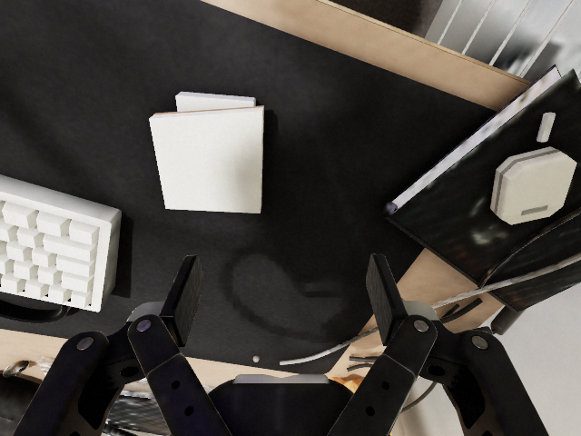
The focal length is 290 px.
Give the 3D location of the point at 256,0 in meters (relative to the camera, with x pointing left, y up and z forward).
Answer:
(0.021, 0.131, 0.177)

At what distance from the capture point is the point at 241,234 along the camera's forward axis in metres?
0.28

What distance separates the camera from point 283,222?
0.27m

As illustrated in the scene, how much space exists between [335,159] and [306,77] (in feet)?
0.21

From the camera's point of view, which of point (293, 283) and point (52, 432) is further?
point (293, 283)

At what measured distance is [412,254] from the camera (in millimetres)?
295

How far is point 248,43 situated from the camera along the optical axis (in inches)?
7.34

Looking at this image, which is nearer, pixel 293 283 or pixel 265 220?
pixel 265 220

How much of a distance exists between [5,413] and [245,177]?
49.4 centimetres

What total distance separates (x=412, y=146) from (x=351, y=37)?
91mm

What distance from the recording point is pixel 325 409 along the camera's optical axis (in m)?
0.09

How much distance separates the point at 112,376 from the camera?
0.345 feet

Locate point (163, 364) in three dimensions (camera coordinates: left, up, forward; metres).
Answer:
(0.039, -0.045, 0.091)

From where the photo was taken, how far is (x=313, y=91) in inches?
8.02

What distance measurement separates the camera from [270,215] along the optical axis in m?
0.27

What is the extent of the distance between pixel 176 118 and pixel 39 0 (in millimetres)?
99
